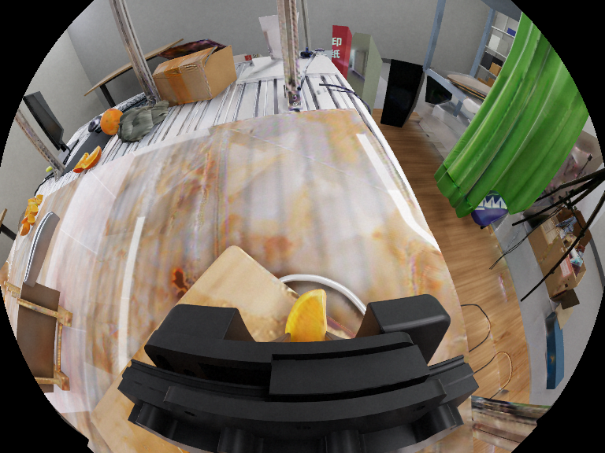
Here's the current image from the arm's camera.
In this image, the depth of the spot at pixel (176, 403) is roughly 0.9 inches.
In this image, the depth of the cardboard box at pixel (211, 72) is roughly 14.4 inches.
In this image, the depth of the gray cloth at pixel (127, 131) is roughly 13.5 inches.
